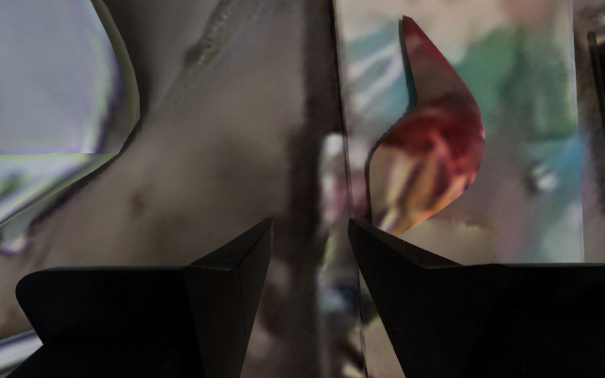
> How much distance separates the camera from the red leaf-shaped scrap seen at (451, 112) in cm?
14.6 cm.
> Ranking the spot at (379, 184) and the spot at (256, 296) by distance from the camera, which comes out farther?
The spot at (379, 184).
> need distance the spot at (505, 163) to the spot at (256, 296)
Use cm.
25.1 cm.
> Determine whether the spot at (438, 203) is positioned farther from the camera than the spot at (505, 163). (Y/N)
N.
